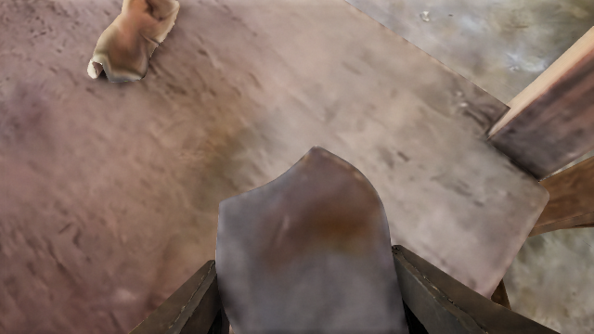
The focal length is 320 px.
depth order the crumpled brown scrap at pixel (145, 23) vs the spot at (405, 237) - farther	The crumpled brown scrap at pixel (145, 23).
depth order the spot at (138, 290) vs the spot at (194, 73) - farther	The spot at (194, 73).
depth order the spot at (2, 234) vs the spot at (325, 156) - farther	The spot at (2, 234).
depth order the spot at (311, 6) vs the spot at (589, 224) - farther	The spot at (589, 224).
